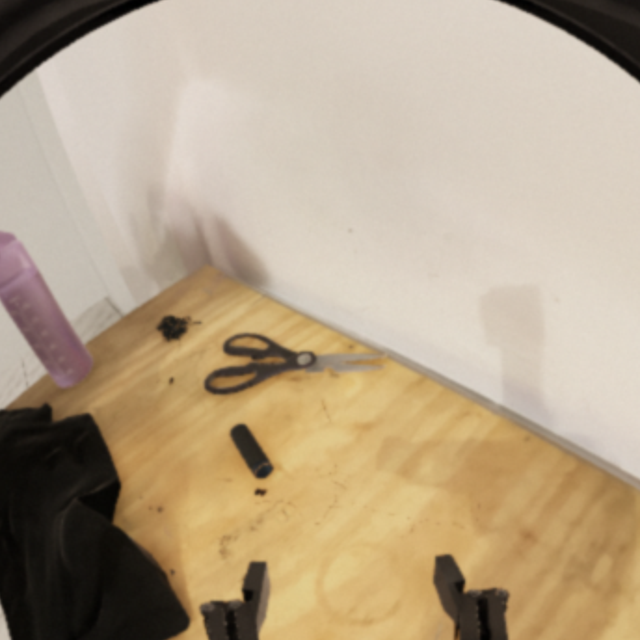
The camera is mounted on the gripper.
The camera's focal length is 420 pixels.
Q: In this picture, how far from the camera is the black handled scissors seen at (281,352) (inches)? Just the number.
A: 19.2
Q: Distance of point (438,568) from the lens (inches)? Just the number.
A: 5.8
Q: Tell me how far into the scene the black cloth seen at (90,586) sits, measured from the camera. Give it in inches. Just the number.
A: 10.4
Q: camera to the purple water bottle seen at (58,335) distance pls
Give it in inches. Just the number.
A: 20.0
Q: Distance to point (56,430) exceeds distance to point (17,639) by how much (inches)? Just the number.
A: 8.7
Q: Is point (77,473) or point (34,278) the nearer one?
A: point (77,473)
